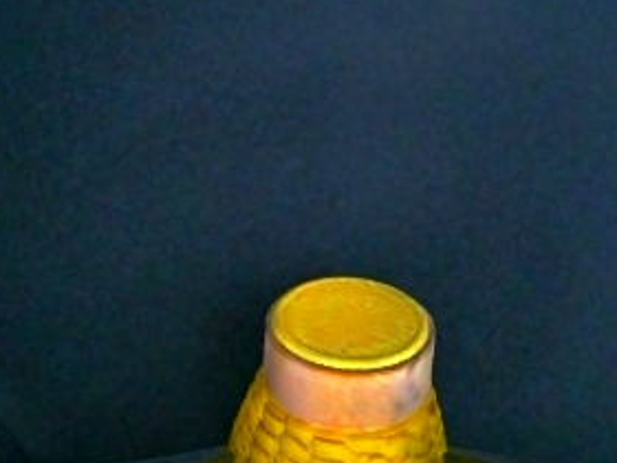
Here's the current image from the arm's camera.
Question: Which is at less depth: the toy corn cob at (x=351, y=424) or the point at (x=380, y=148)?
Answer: the toy corn cob at (x=351, y=424)

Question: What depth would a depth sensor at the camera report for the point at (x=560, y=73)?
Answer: 20.6cm

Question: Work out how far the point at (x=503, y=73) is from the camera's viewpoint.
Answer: 20.6cm

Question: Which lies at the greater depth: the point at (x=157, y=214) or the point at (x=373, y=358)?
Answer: the point at (x=157, y=214)

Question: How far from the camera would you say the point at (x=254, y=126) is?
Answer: 20.9cm

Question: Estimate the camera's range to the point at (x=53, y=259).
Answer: 21.8cm

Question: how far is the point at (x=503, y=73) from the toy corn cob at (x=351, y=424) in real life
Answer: 7.2cm

